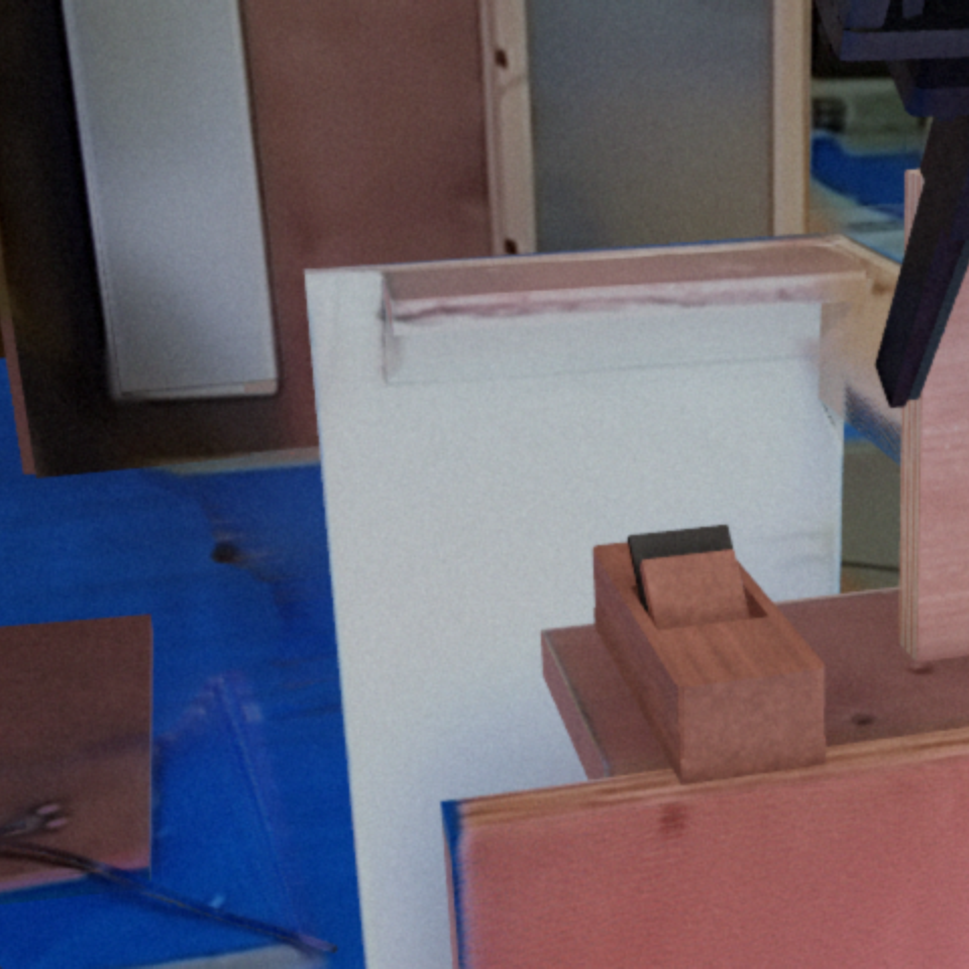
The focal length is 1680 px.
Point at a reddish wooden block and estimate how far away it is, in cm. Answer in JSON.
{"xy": [687, 681], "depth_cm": 42.7}
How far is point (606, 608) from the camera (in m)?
0.51
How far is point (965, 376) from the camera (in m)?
0.48
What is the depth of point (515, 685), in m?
1.20
